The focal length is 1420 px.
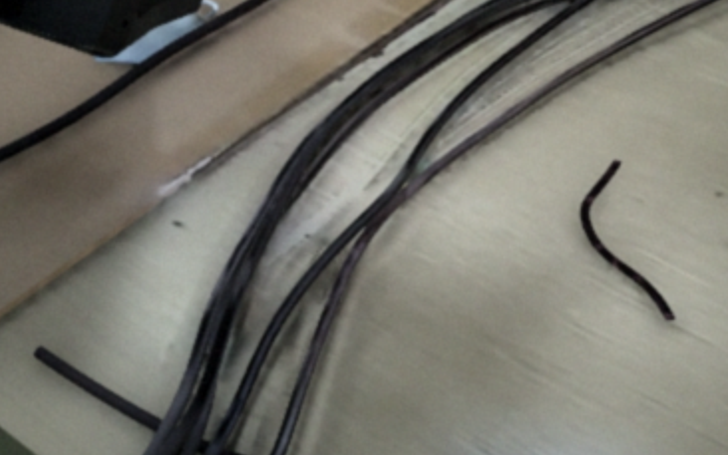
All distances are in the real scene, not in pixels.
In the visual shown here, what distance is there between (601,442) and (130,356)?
0.18 metres

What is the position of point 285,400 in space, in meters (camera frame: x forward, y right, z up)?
(0.517, -0.028, -0.062)

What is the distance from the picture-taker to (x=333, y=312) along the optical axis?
0.54 meters

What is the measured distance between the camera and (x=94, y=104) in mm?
635

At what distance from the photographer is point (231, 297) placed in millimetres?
533

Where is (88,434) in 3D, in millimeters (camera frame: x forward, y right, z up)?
(509, -98, -73)

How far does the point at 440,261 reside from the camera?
0.57 meters

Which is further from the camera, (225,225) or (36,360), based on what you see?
(225,225)

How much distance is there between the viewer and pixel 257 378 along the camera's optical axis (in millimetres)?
525

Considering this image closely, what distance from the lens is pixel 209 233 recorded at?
584 millimetres

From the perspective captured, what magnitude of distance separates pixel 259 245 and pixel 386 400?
84 millimetres

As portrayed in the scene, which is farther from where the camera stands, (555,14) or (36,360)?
(555,14)

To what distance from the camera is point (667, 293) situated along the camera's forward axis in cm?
54.9

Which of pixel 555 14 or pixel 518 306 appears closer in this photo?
pixel 518 306

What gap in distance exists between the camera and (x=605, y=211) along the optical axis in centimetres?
58.5

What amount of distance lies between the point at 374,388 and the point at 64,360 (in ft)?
0.39

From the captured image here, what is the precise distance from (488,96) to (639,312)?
14.6cm
